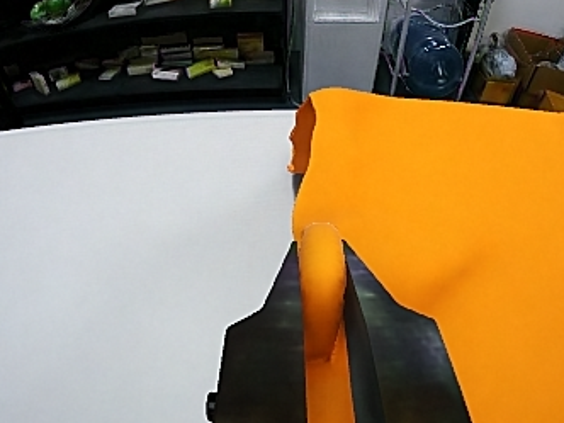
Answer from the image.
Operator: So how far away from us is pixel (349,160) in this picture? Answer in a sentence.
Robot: Pixel (349,160) sits about 12.4 centimeters away.
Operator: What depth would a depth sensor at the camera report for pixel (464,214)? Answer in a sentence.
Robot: The camera is 11.5 centimeters from pixel (464,214).
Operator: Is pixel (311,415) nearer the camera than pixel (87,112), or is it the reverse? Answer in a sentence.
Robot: That's pixel (311,415).
